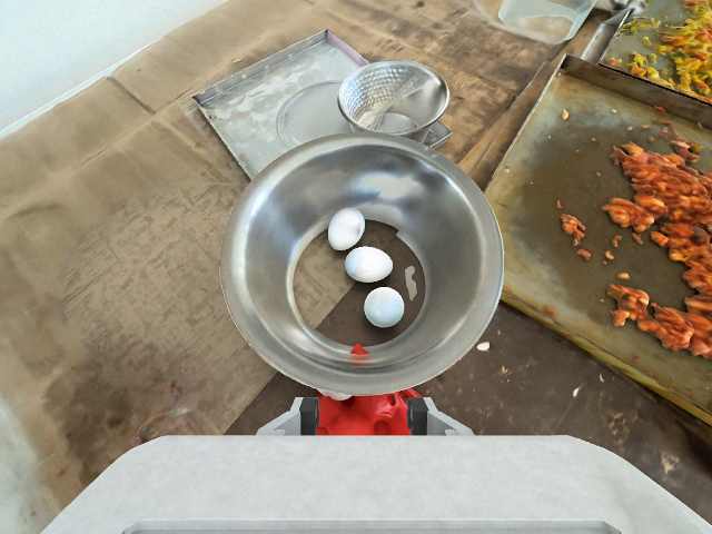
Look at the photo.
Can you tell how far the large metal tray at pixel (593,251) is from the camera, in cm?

34.9

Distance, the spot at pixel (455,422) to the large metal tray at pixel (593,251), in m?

0.356

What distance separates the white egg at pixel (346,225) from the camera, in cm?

32.3

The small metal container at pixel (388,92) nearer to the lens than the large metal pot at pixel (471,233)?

No.

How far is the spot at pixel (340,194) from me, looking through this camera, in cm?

32.7

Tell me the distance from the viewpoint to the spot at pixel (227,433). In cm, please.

29.0

